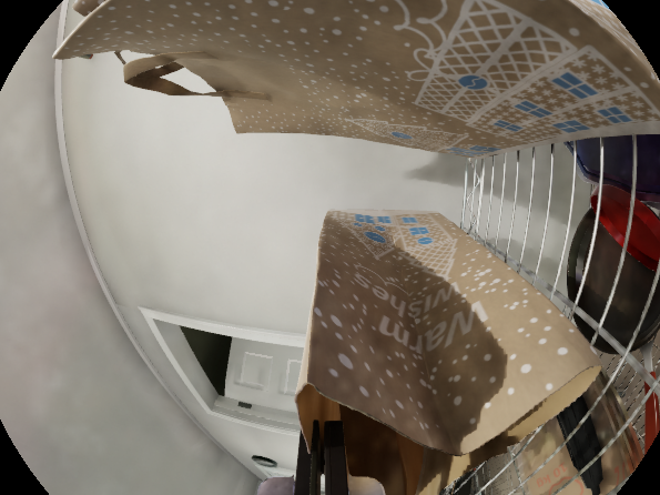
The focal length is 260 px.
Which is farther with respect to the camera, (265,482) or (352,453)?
(352,453)

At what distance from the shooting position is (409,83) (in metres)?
0.132

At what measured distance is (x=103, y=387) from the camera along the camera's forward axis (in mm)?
827

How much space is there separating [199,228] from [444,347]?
710 millimetres

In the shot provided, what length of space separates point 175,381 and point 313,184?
56.78 inches

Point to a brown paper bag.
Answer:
[474,377]

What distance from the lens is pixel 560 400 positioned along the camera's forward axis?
0.211 ft

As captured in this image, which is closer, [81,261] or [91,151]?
[91,151]

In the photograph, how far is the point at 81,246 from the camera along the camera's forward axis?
80.8 centimetres

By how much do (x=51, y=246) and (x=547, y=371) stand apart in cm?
141.4

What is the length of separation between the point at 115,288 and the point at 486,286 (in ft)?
4.444

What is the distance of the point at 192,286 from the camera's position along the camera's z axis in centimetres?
78.4

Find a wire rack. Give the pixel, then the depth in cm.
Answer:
(555,290), 14.6 cm

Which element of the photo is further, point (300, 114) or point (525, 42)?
point (300, 114)

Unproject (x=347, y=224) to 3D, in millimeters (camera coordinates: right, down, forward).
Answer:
(21, -26, 296)

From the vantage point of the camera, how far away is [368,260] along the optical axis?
0.714 ft

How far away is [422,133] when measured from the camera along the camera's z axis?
0.743 ft

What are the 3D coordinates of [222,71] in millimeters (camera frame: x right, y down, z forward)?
(-101, -166, 187)

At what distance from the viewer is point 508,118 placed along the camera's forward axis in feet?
0.414
